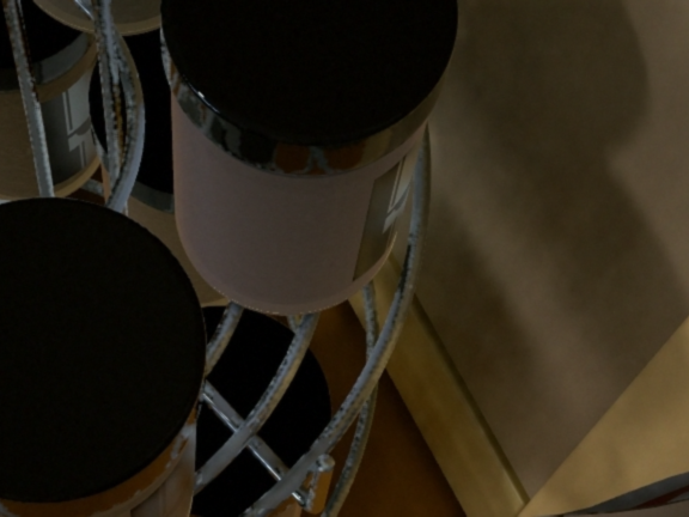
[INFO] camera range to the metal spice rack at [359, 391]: 0.357 m
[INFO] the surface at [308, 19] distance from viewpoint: 0.311 m
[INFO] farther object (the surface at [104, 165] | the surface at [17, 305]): the surface at [104, 165]
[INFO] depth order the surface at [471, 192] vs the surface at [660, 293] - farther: the surface at [471, 192]
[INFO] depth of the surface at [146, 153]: 0.440 m
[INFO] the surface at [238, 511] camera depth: 0.415 m
